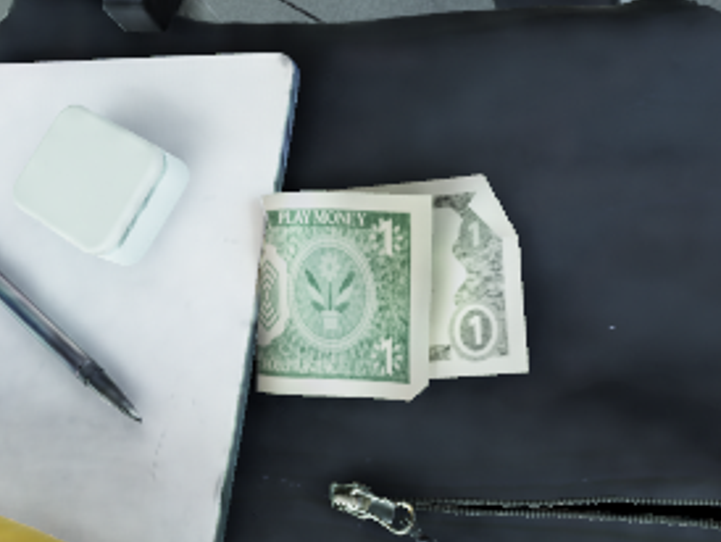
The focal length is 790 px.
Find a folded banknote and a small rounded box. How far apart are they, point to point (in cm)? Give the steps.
Folded banknote: at (356, 277), depth ≈ 25.6 cm
Small rounded box: at (67, 177), depth ≈ 27.9 cm
Offset in the image plane ≈ 10.9 cm
Depth offset = 27.9 − 25.6 = 2.3 cm
Distance = √(offset in the image plane² + depth offset²) = √(10.9² + 2.3²) = 11.1 cm
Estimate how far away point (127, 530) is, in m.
0.254
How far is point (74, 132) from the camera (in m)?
0.284
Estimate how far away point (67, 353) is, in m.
0.271
